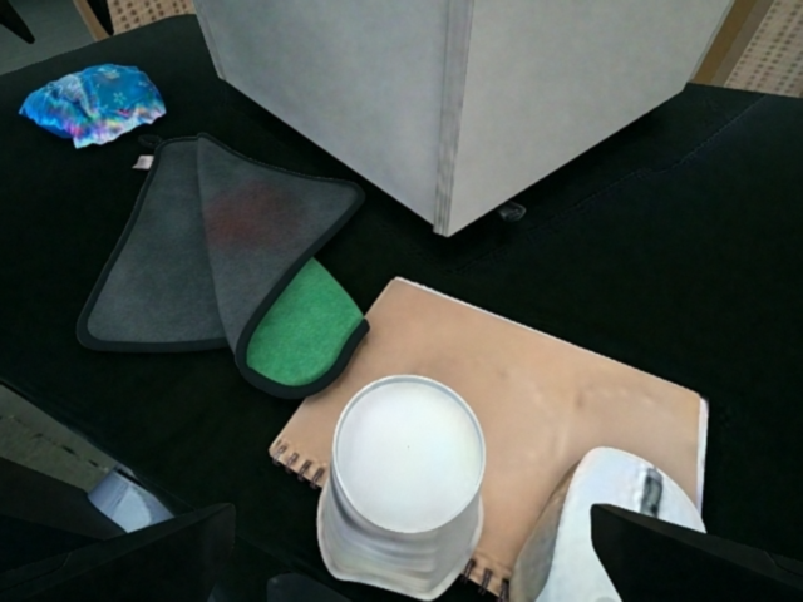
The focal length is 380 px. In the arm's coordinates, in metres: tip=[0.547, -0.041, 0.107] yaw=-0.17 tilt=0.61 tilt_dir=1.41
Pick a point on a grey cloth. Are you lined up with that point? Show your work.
Grey cloth: at (249, 295)
Where the gripper would land if lowered straight down: (411, 550)
Offset right in the image: about -0.107 m
Offset up in the image: about 0.153 m
Image right, in the arm's axes = (cos(yaw), sin(yaw)) = (cos(-0.17), sin(-0.17)) = (0.986, -0.169)
Image up, in the arm's axes = (-sin(yaw), cos(yaw)) = (0.169, 0.986)
Move = offset right * image right + offset up * image up = -0.107 * (0.986, -0.169) + 0.153 * (0.169, 0.986) = (-0.080, 0.169) m
Goal = tip + move = (0.547, -0.041) + (-0.080, 0.169) = (0.467, 0.128) m
Length of the move = sqrt((-0.080)^2 + 0.169^2) = 0.187 m
Lined up (within 0.02 m)? 0.187 >= 0.02, so no
